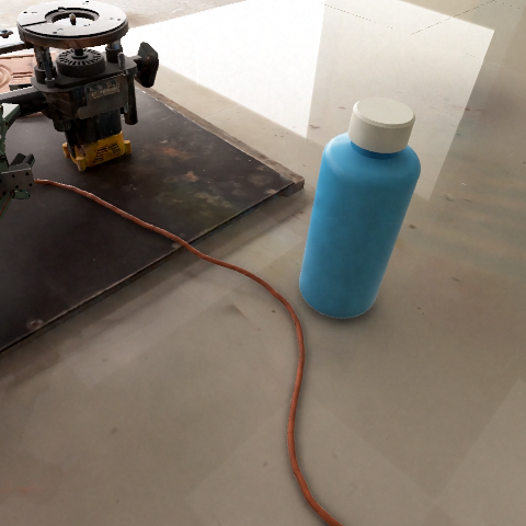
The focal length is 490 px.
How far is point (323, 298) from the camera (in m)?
0.654
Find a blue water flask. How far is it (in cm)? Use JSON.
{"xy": [349, 279], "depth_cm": 61.7}
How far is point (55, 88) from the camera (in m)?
0.737
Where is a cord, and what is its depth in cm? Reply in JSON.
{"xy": [185, 244], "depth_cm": 72.2}
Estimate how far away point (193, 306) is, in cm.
68.2
